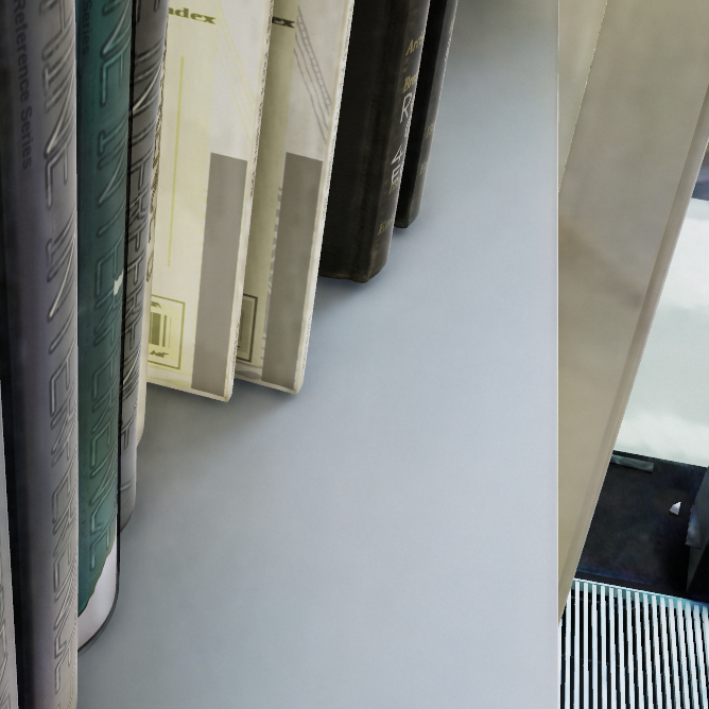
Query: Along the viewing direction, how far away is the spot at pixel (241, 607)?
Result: About 40.6 centimetres.
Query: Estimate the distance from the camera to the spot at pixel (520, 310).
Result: About 55.1 centimetres.
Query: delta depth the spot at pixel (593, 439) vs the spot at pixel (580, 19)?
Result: About 23.1 centimetres.
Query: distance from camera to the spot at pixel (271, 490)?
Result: About 44.8 centimetres.
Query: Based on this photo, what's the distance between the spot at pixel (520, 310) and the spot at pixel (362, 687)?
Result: About 20.6 centimetres.
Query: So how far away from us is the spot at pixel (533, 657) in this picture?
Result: About 40.6 centimetres.
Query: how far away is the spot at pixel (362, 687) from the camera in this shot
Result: About 38.8 centimetres.
